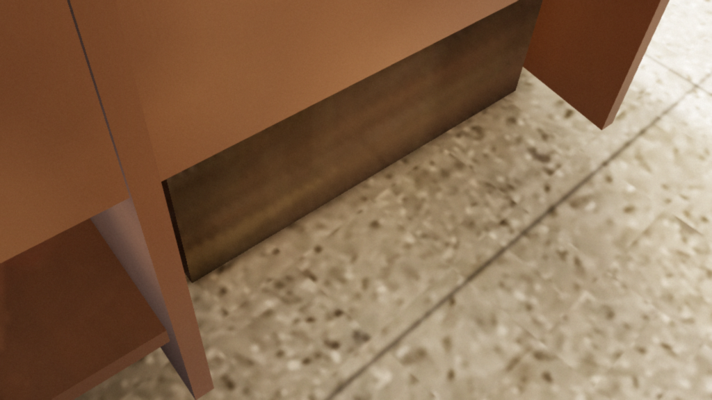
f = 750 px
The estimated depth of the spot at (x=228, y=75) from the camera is 397 millimeters.
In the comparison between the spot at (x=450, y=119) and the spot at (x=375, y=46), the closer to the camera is the spot at (x=375, y=46).
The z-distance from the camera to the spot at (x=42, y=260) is 597 millimeters.
